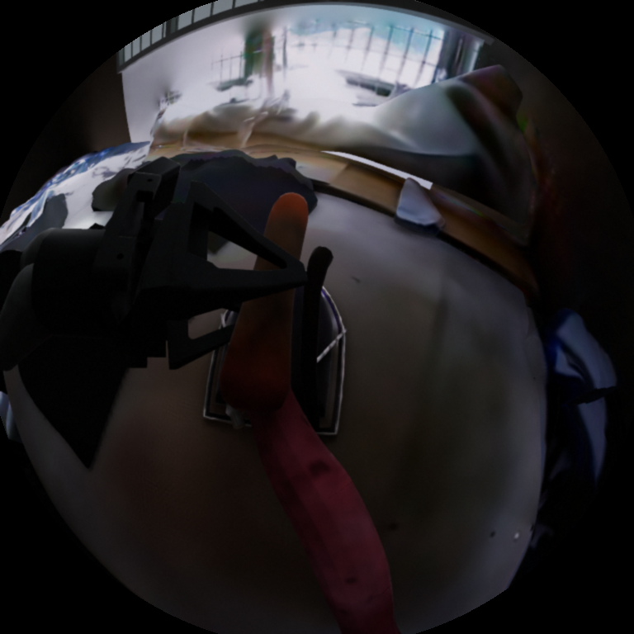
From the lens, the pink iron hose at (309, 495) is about 10.6 centimetres away.
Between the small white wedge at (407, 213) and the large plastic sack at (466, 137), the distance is 28.5 centimetres.
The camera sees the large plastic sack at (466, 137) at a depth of 34.9 centimetres.
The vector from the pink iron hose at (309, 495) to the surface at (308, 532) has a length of 2.7 centimetres.
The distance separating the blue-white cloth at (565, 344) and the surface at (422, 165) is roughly 53.3 centimetres.
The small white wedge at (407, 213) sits 42.9 centimetres from the camera.
